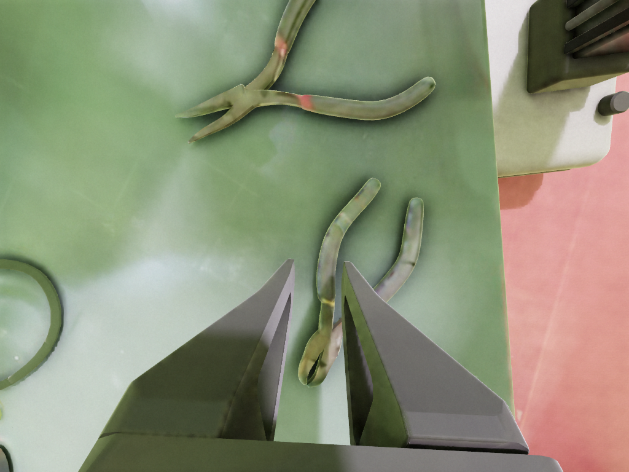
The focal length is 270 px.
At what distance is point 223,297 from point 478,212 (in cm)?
13.6

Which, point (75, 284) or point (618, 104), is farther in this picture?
point (618, 104)

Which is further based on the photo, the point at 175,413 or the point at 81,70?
the point at 81,70

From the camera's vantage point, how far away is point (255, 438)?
63 millimetres

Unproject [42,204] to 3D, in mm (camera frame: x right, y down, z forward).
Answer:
(-138, -16, 136)

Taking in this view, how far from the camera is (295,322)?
0.14 meters

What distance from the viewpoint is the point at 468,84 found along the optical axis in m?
0.12

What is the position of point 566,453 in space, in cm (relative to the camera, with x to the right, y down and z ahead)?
(87.8, 76.0, 93.7)

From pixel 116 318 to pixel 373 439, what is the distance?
0.493 feet

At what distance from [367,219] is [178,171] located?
0.10 meters

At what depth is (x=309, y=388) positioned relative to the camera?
15.2 cm

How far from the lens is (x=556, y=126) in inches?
21.63

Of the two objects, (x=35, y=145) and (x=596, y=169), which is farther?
(x=596, y=169)

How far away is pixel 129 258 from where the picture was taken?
0.14 metres

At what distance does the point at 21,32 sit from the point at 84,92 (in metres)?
0.04

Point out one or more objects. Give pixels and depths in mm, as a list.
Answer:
- dark green cord (51, 292): 142 mm
- cutting pliers (326, 346): 140 mm

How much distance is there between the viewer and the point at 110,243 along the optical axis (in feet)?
0.46

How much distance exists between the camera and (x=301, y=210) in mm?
133
